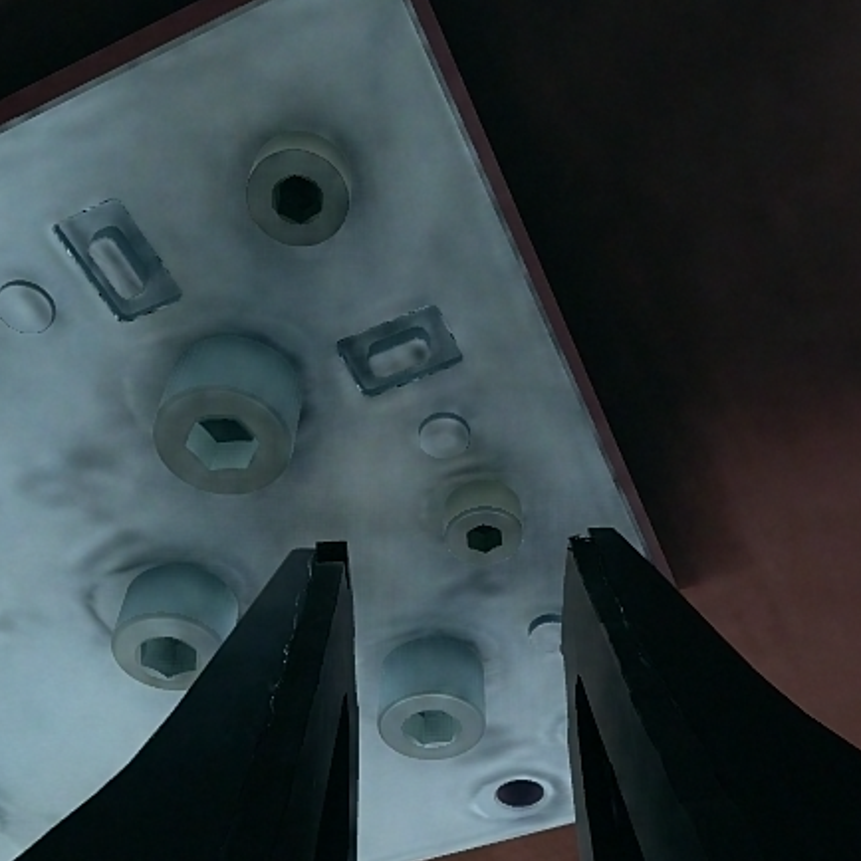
The large screw at <441, 677> is approximately 0.012 m in width.
Looking through the camera, the large screw at <441, 677> is about 0.117 m away.
